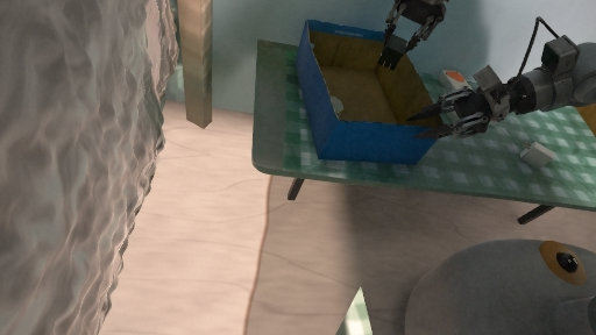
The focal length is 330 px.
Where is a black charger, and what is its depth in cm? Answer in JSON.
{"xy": [395, 48], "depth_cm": 63.4}
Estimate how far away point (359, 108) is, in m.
0.776
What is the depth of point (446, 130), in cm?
57.9
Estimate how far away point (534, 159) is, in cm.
80.4
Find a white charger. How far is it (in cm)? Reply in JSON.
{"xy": [534, 157], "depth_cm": 80.1}
